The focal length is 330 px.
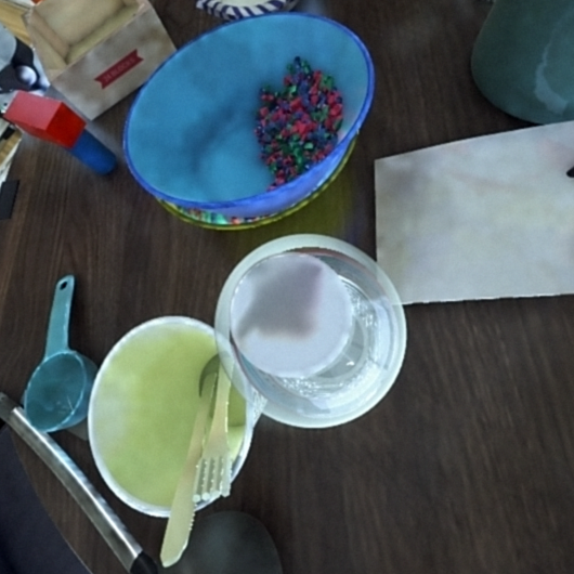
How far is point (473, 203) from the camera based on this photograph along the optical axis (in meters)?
0.25

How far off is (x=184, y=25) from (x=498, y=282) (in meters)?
0.42

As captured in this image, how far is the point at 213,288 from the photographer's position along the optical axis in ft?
0.95

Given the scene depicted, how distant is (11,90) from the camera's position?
0.53 meters

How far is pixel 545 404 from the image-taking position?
0.799 ft

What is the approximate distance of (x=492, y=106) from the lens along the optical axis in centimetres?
28.1

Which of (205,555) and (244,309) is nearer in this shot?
(244,309)

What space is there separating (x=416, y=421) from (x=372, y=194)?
0.574 ft

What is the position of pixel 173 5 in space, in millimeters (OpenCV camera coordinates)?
(-146, -356, 359)

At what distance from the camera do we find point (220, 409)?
0.18 meters

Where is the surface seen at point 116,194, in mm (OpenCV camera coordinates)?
(-187, -102, 322)

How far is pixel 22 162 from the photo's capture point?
351 mm

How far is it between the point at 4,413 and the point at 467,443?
1.236 ft

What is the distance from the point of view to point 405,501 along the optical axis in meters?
0.24

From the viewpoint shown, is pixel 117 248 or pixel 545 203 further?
pixel 117 248

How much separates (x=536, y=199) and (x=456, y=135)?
0.08 meters

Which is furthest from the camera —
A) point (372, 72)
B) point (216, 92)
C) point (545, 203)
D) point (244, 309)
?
point (216, 92)
